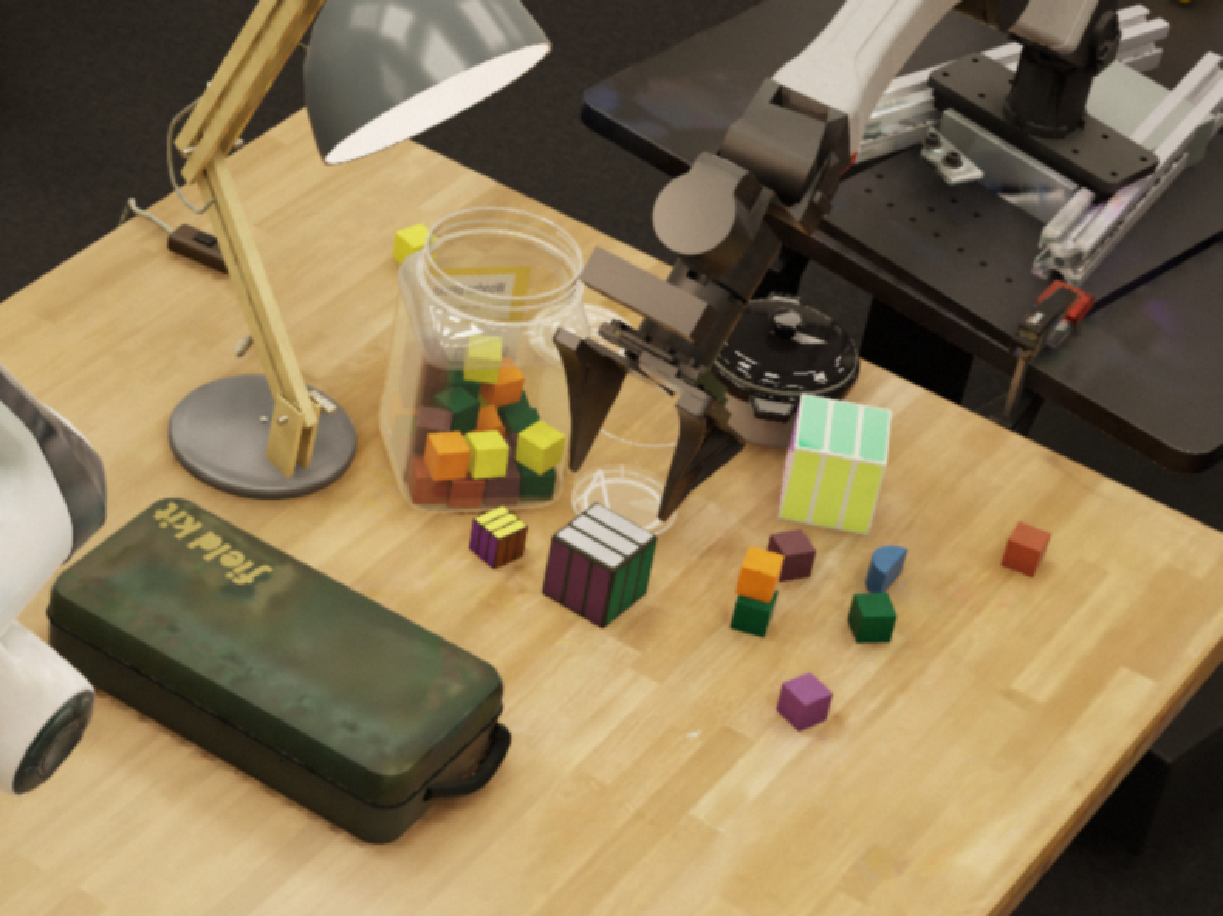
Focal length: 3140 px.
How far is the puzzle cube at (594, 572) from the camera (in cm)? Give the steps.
Actual span ≈ 7.6 cm
Edges: (572, 611), (626, 518)
Apparent span = sqrt((626 - 572)^2 + (611 - 518)^2) = 108 px
Depth = focal length * actual span / apparent span = 3140 * 7.6 / 108 = 221.0 cm
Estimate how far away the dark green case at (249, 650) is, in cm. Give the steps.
Actual span ≈ 31.1 cm
Edges: (84, 555), (484, 785)
Apparent span = sqrt((484 - 84)^2 + (785 - 555)^2) = 461 px
Depth = focal length * actual span / apparent span = 3140 * 31.1 / 461 = 211.8 cm
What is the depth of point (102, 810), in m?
2.033
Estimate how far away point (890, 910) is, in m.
2.043
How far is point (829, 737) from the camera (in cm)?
216.3
